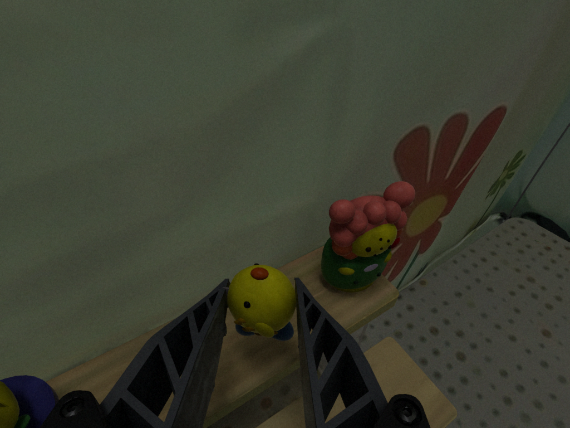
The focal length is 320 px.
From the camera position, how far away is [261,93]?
4.73 inches

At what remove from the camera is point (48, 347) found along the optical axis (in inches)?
5.64

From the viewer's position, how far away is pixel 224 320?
0.118 meters

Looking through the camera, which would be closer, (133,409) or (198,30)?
(133,409)

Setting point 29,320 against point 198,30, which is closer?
point 198,30

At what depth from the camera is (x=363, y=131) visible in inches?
6.66

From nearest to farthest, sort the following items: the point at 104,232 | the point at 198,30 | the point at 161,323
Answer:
the point at 198,30 → the point at 104,232 → the point at 161,323

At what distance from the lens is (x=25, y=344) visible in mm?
136

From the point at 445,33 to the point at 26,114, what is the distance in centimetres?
18.1

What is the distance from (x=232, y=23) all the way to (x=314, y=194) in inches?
3.69

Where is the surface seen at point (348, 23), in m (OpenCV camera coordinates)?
(0.024, -0.071, 0.119)

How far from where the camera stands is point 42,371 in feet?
0.490

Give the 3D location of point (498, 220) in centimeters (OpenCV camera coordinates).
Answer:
(34.0, 1.0, 50.7)

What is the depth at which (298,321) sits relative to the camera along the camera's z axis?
11.0 cm

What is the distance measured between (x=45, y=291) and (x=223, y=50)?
113 millimetres

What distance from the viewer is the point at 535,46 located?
0.196 m

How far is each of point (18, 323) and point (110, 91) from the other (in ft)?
0.338
